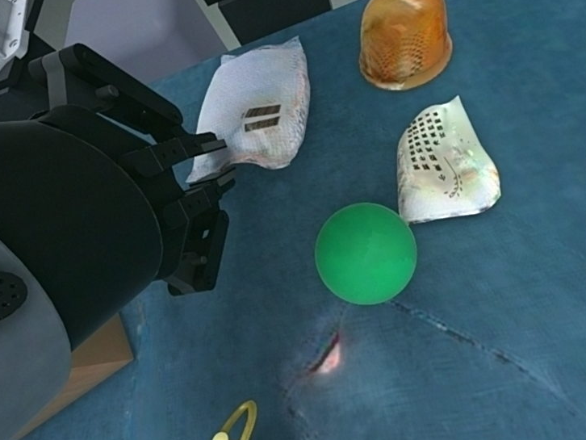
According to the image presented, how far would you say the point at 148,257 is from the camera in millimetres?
114

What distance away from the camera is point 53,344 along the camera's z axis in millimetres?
76

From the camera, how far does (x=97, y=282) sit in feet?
0.31

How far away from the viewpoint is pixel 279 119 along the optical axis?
0.23m

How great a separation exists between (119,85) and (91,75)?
0.038 ft

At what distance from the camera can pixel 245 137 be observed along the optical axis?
0.754 ft

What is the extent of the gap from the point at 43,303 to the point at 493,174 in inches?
8.72

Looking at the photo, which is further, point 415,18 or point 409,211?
point 415,18

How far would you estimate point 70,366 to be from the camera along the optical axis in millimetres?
84

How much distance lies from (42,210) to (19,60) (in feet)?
2.02

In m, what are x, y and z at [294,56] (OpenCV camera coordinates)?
(0.008, -0.157, 0.284)

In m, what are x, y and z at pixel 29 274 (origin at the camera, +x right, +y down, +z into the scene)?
(-0.056, 0.013, 0.072)

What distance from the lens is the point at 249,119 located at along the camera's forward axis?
0.753ft

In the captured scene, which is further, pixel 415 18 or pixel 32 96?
pixel 32 96

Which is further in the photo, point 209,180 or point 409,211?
point 209,180

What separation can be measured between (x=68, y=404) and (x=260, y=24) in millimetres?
474

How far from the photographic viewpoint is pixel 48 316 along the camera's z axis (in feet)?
0.24
